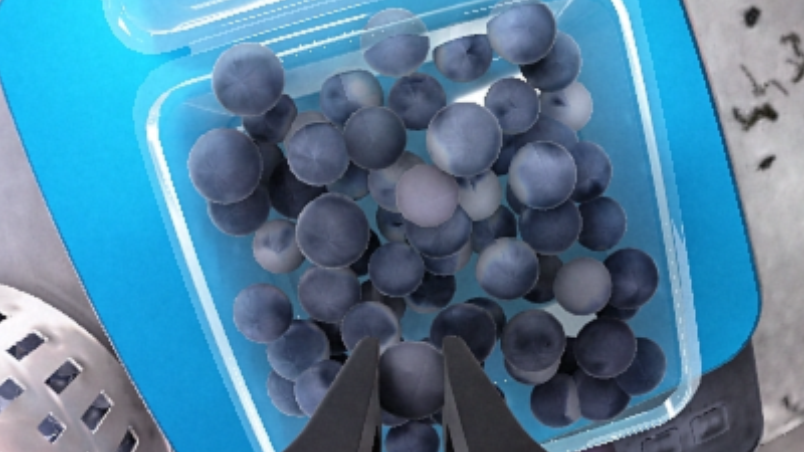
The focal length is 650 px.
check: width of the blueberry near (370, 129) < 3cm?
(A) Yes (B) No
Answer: A
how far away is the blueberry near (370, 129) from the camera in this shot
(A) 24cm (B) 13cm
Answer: B
